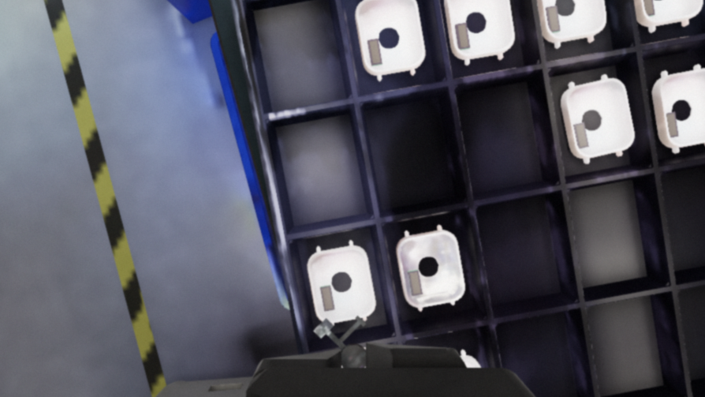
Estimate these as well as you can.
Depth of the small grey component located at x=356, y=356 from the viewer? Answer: Maybe 18 centimetres.
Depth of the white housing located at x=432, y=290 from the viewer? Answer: Maybe 26 centimetres.
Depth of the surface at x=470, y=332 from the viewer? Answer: Maybe 26 centimetres.
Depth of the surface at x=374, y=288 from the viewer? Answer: Maybe 26 centimetres.
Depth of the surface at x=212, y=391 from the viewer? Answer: Maybe 95 centimetres.
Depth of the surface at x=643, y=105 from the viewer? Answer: Maybe 25 centimetres.
